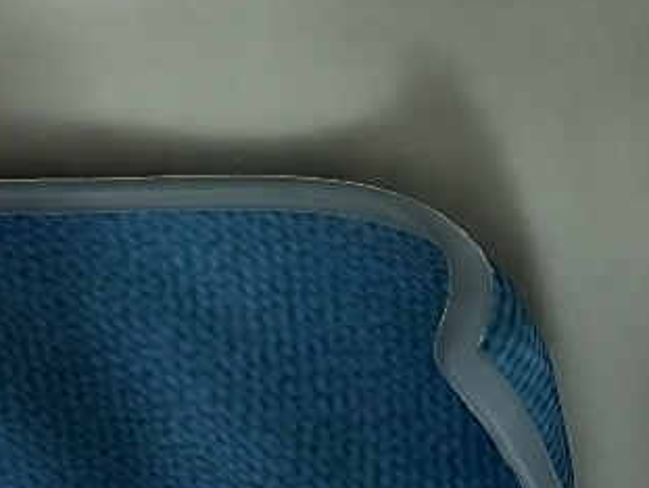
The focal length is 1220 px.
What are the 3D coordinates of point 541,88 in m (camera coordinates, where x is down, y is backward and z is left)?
(-0.016, -0.123, -0.022)

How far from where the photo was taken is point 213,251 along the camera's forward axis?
0.134m

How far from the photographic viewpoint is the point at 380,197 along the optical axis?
124 millimetres

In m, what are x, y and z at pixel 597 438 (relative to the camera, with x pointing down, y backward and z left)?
(0.023, -0.141, -0.032)

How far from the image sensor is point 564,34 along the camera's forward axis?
12.0cm

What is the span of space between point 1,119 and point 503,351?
0.191ft

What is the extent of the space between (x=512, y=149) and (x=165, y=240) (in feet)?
0.125

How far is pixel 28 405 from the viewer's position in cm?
14.5

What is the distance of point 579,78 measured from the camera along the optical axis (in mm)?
122

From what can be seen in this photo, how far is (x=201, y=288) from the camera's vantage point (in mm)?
136

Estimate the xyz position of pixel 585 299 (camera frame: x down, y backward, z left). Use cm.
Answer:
(0.6, -13.3, -2.9)

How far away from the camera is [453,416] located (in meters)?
0.139

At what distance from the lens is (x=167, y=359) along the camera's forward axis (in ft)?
0.460

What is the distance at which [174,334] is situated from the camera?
139mm
